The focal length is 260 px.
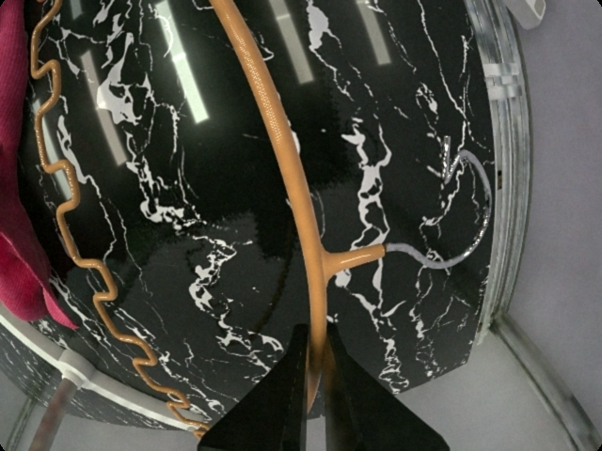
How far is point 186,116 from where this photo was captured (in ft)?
0.411

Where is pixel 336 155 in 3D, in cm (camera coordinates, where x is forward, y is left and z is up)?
(14.4, -2.0, 4.1)

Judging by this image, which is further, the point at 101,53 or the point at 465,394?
the point at 465,394

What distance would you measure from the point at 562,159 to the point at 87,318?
1.591 feet

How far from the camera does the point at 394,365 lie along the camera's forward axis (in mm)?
244

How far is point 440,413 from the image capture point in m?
0.238

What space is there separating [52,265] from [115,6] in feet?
0.711

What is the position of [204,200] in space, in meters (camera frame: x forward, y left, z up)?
(0.148, 0.058, 0.015)

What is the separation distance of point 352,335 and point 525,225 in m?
0.245

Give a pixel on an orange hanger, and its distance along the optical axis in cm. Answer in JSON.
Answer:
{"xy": [267, 102], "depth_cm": 6.0}

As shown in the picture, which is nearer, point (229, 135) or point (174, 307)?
point (229, 135)

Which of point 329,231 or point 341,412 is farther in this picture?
point 329,231

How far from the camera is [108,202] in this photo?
14.0 centimetres

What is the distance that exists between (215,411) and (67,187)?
30.8cm

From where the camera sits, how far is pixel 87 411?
292mm

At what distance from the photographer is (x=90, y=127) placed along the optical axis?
0.117 meters

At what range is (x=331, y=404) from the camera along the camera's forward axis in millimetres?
77

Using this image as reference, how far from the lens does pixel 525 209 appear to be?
0.213m
